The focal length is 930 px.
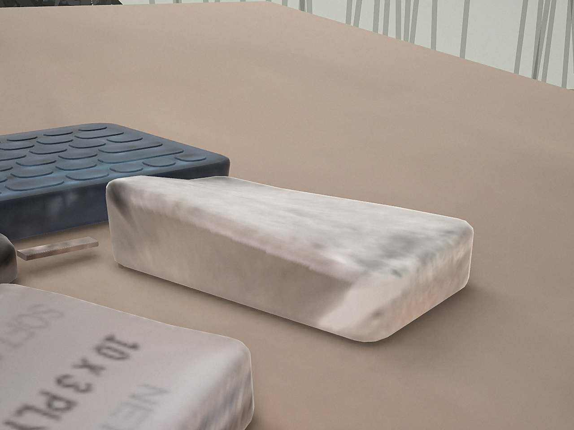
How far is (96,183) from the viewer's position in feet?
1.135

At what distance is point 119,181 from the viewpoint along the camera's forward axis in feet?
0.998

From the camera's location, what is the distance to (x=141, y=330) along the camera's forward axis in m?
0.213

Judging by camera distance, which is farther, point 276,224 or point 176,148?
point 176,148

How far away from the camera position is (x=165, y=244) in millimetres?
289

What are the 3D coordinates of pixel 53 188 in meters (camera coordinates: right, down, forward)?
(-0.085, -0.010, 0.340)

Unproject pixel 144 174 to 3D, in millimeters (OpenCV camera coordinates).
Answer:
(-55, -15, 358)

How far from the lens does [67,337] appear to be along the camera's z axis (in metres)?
0.207

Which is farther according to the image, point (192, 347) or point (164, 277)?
point (164, 277)

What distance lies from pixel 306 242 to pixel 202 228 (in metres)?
0.034

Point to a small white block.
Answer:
(269, 261)

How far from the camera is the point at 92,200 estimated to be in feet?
1.127

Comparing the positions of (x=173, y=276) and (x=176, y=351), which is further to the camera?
(x=173, y=276)

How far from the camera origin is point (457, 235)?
277mm

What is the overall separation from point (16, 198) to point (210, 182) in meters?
0.068

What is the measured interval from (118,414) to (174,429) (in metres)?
0.012

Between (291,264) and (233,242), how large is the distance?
0.022 metres

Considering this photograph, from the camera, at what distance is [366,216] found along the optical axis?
0.960ft
